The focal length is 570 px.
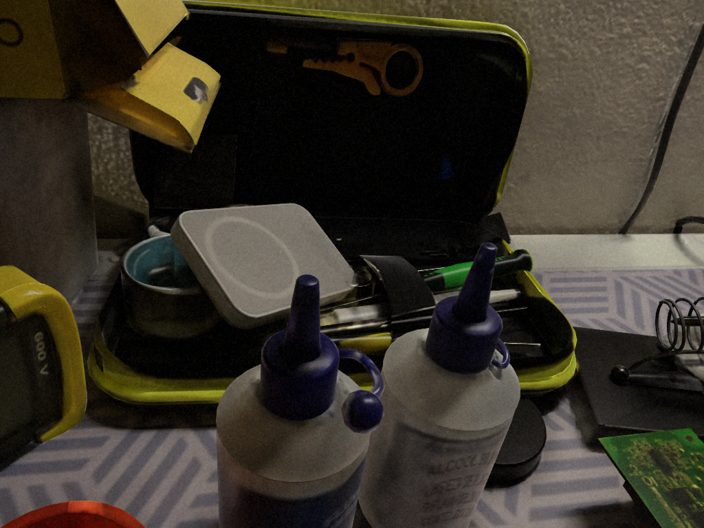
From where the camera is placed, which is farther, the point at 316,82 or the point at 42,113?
the point at 316,82

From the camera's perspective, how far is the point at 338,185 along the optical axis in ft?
1.366

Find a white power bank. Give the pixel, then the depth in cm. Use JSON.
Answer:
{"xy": [231, 240], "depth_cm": 30.8}

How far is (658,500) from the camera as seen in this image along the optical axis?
0.228 metres

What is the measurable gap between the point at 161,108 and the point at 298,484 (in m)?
0.165

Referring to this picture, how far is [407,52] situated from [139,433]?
28.0 centimetres

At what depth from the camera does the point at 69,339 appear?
9.67 inches

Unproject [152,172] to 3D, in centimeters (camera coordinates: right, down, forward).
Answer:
(-13.7, -6.3, 38.8)

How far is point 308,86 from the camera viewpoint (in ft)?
1.231

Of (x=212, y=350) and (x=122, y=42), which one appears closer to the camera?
(x=122, y=42)

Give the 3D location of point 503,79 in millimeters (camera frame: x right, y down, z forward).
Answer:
(106, -129, 394)

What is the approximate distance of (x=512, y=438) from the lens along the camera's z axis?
277 millimetres

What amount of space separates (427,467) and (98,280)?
255 millimetres

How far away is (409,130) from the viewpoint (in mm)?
403

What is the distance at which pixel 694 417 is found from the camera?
298 millimetres

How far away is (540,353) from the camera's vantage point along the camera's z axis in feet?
1.119

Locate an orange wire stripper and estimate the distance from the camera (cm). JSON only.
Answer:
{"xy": [367, 69], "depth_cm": 35.9}

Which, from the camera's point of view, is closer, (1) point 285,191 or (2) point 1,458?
(2) point 1,458

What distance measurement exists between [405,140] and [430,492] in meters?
0.262
